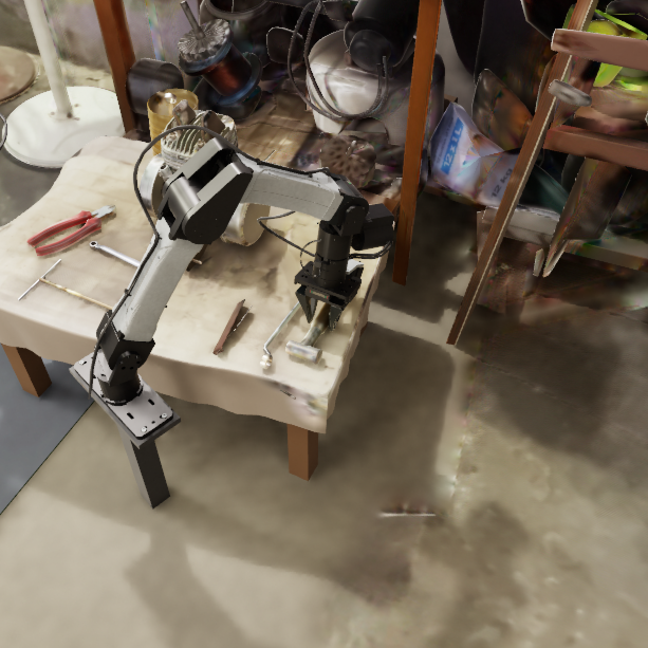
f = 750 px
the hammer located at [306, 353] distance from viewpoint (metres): 1.27
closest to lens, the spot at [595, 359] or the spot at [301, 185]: spot at [301, 185]
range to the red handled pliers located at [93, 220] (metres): 1.50
